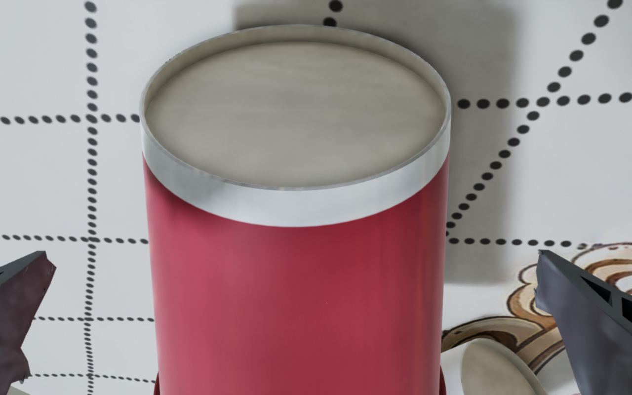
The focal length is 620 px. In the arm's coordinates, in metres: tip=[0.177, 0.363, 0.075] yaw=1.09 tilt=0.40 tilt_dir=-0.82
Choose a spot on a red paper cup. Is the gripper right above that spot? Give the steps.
Red paper cup: at (358, 139)
Going straight down, the gripper lands at: (297, 274)
Offset right in the picture ~ 0.009 m
Offset up in the picture ~ 0.011 m
Picture right, in the arm's axes = (cos(yaw), sin(yaw)) = (cos(1.09), sin(1.09)) = (0.462, 0.887)
Picture up, in the arm's axes = (-sin(yaw), cos(yaw)) = (-0.887, 0.462)
Move = offset right * picture right + offset up * picture up = 0.009 * (0.462, 0.887) + 0.011 * (-0.887, 0.462) = (-0.006, 0.013) m
Target = tip + move = (0.177, 0.363) + (-0.006, 0.013) = (0.171, 0.376) m
Distance to move = sqrt((-0.006)**2 + 0.013**2) = 0.014 m
Lined up (within 0.02 m)? 0.014 < 0.02, so yes
